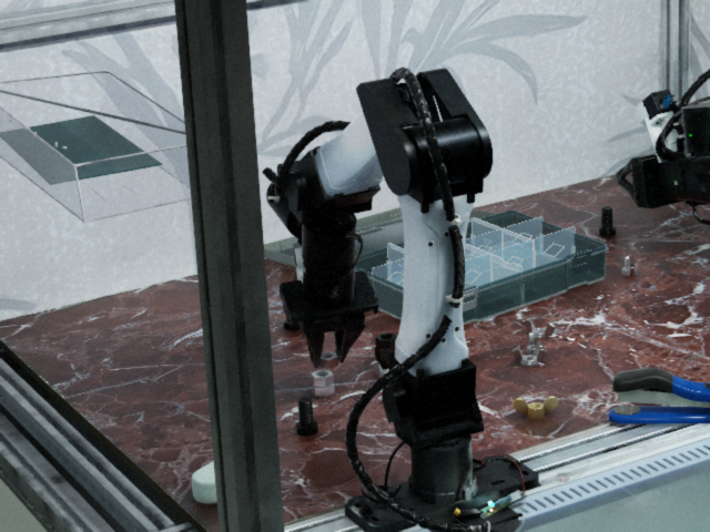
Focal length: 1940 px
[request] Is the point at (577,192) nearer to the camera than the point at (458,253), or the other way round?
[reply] The point at (458,253)
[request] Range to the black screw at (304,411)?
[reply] 216 cm
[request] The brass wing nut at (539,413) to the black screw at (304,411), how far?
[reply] 26 cm
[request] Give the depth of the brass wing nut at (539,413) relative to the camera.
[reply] 218 cm
